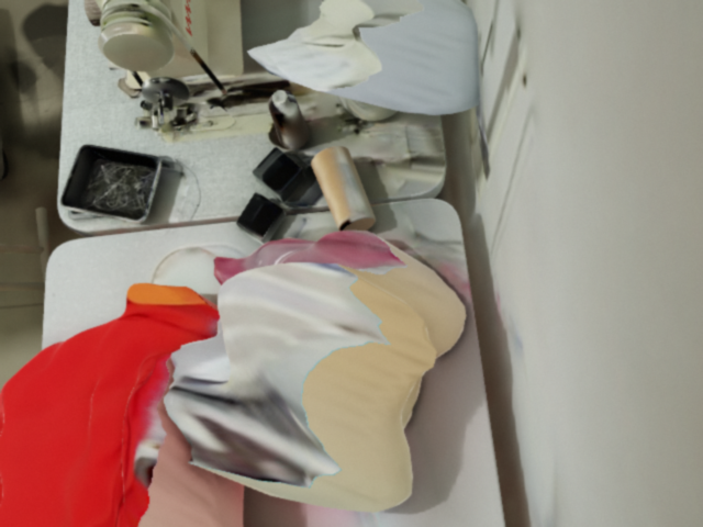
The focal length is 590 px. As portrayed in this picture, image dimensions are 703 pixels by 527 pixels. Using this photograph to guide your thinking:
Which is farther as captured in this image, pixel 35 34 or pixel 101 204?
pixel 35 34

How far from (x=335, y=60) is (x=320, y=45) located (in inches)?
1.13

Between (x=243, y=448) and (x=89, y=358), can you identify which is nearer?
(x=243, y=448)

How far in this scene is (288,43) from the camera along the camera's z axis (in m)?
0.658

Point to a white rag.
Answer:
[377, 57]

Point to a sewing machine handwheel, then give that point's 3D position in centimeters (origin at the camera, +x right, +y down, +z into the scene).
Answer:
[144,46], at (-23.3, -24.4, 66.8)

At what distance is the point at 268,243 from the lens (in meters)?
0.713

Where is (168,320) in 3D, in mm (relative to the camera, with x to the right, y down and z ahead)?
(-206, 64, 670)

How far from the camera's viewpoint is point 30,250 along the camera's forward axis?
1522 mm

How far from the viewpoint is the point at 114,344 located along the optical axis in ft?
2.187

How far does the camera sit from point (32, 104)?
169.3cm

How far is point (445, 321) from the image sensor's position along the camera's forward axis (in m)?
0.673

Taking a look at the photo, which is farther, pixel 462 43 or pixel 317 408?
pixel 462 43

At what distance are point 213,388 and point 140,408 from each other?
73mm

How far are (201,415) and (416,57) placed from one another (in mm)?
447

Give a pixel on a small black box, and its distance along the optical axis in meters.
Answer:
[277, 178], 0.760 meters

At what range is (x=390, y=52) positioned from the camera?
65.3 centimetres

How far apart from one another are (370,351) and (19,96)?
1.591m

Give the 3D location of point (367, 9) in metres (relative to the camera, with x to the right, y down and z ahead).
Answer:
(0.018, -0.284, 0.666)

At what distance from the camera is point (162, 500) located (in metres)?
0.556
